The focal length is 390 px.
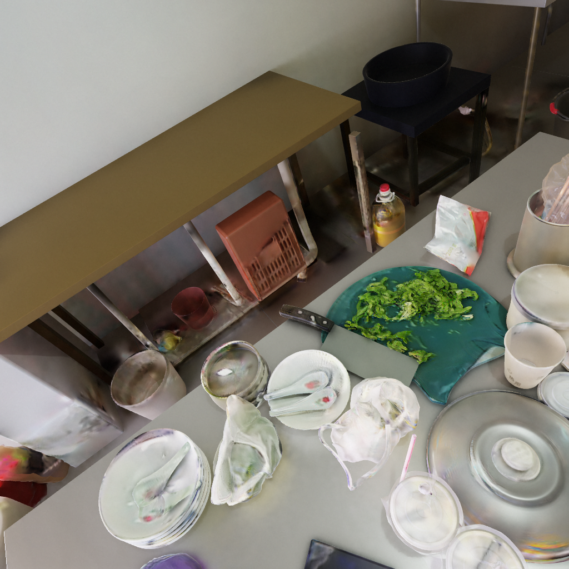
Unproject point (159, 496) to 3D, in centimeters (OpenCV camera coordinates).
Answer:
(-20.4, 34.5, 63.4)

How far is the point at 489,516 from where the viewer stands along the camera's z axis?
1.719 ft

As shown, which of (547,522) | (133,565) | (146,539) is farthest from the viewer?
(133,565)

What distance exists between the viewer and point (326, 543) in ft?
1.88

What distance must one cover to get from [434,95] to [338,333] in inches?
52.44

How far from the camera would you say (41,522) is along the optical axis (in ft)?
2.36

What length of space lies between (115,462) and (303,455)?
12.38 inches

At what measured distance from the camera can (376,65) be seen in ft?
5.88

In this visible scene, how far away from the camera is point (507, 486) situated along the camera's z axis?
532 millimetres

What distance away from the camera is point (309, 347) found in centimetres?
80.1

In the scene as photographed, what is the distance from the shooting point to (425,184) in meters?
1.92

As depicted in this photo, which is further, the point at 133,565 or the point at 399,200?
the point at 399,200

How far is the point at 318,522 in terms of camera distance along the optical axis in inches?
23.59

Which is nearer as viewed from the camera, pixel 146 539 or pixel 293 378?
pixel 146 539

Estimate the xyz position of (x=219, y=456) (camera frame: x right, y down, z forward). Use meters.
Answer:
(-0.099, 0.262, 0.594)

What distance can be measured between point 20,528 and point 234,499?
44.7cm

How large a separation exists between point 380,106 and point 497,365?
1.38 m

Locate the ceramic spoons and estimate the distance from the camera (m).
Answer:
(313, 384), 0.731 m
